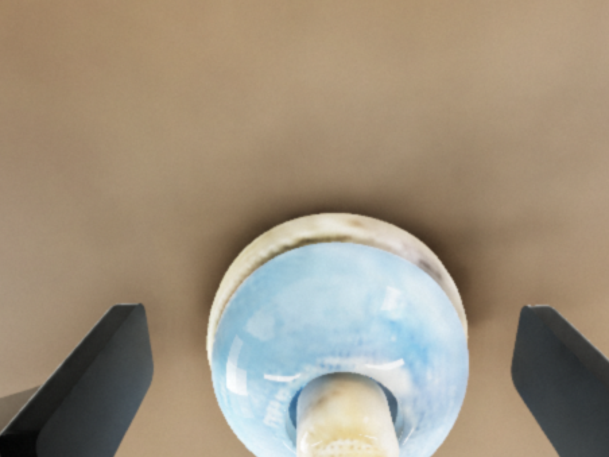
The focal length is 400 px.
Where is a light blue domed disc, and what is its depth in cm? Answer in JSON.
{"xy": [345, 337], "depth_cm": 7.5}
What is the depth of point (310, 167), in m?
0.099
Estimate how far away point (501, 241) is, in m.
0.105
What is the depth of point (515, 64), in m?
0.093
